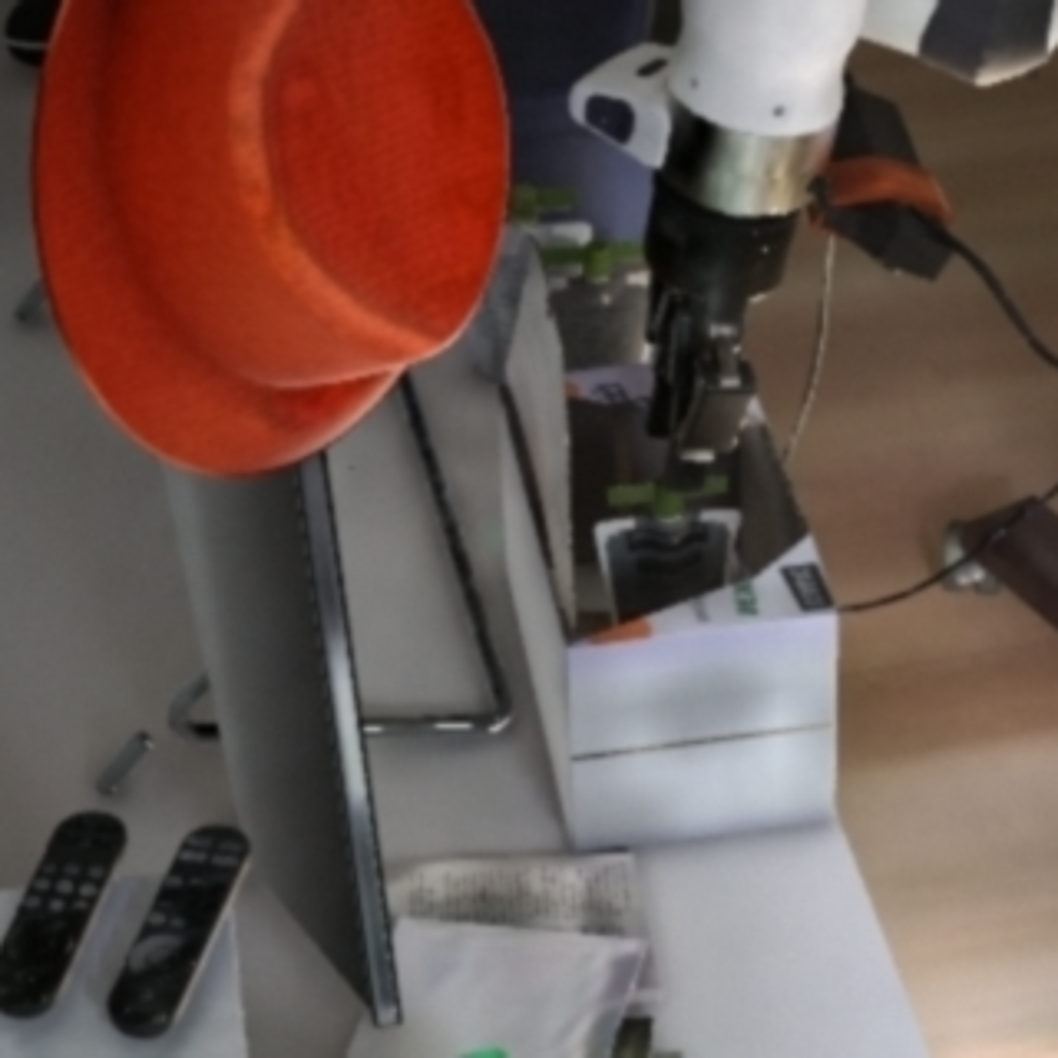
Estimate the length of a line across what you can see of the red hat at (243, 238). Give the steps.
True span ≈ 18.2 cm
Edge pixels: (37, 238), (499, 238)
Apparent span = 499 − 37 = 462 px
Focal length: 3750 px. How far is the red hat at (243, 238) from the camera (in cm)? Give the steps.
Distance from the camera = focal length × true span / apparent span = 3750 × 18.2 / 462 = 147.7 cm
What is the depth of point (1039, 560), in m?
3.004
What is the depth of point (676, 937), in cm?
189.8
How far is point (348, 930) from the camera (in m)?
1.774
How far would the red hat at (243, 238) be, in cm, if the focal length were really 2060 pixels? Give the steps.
Distance from the camera = focal length × true span / apparent span = 2060 × 18.2 / 462 = 81.2 cm
